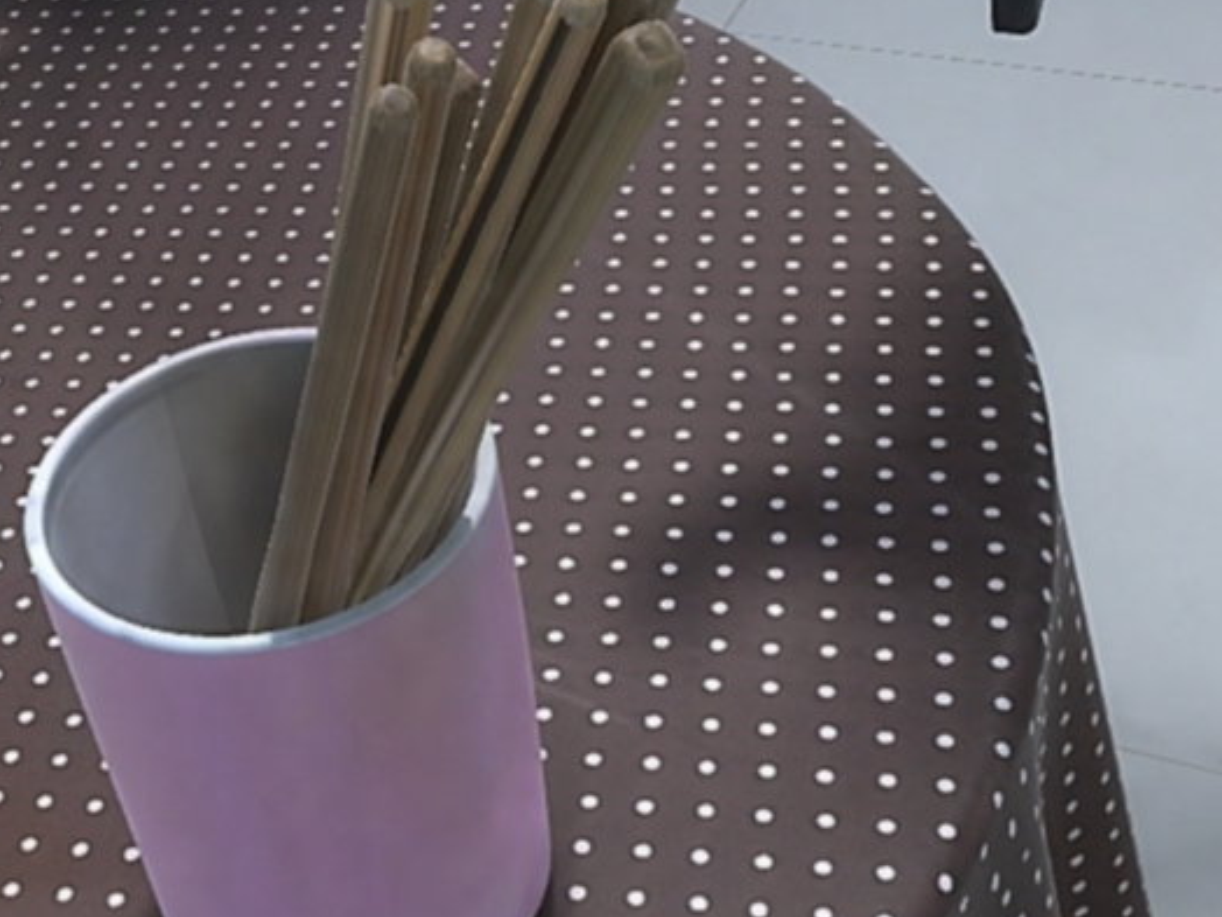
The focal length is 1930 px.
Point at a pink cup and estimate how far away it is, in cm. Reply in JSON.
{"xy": [385, 890], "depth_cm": 35.2}
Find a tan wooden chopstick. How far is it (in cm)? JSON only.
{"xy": [502, 201], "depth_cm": 20.6}
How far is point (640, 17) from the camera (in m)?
0.183
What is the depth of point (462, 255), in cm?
21.8
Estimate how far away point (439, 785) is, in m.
0.341
